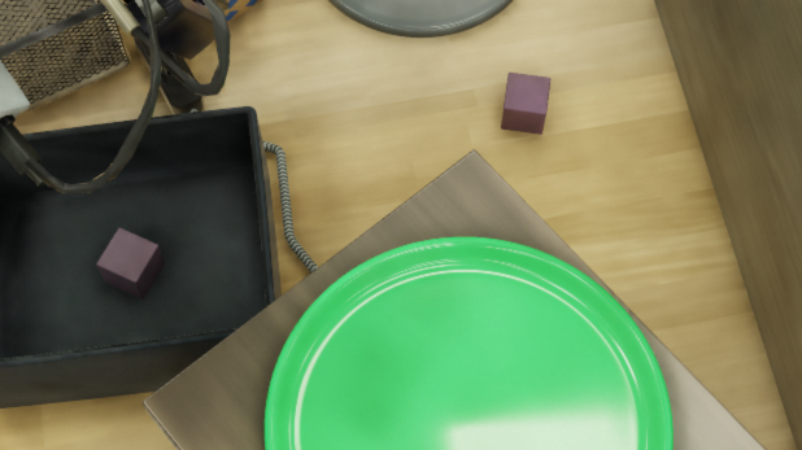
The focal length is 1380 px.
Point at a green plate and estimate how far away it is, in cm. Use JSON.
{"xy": [528, 366], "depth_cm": 60.7}
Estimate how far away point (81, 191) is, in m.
0.62
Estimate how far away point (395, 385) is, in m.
0.60
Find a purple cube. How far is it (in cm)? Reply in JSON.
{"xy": [524, 113], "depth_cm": 80.4}
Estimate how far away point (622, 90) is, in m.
0.84
